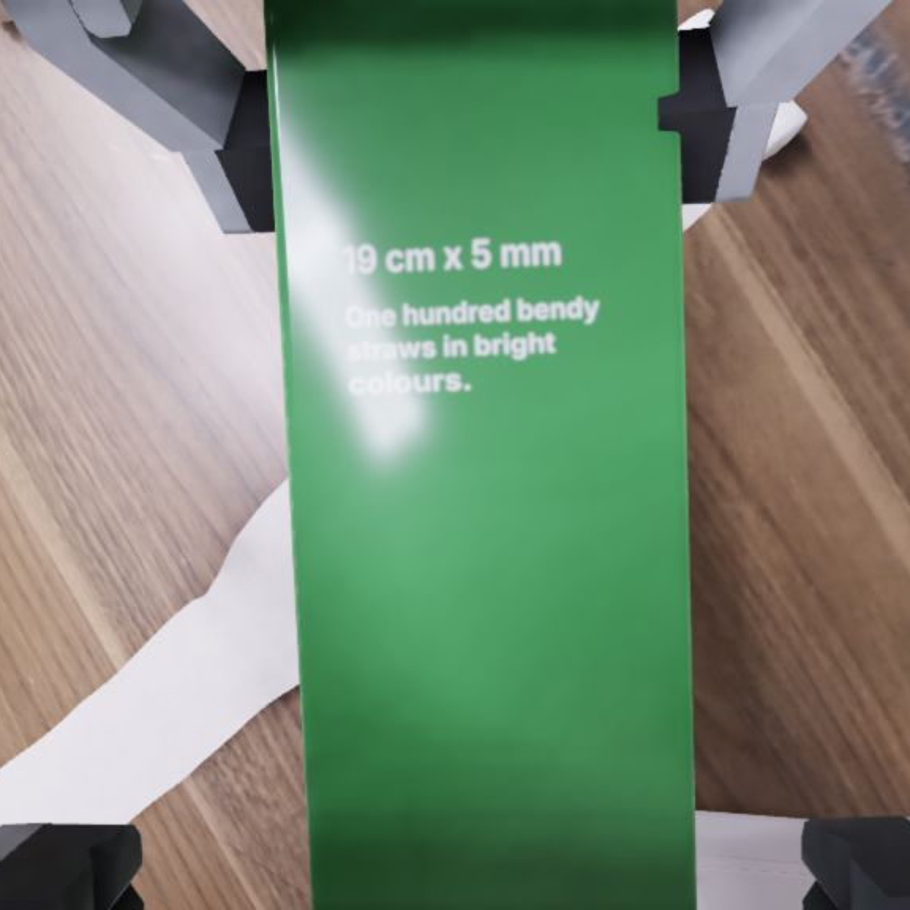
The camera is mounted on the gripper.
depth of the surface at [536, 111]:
9.5 cm
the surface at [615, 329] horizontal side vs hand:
Right
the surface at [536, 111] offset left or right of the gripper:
Right 0.9 cm
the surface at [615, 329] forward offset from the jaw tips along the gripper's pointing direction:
1.3 cm
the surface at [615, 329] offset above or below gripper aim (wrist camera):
Up 6.6 cm
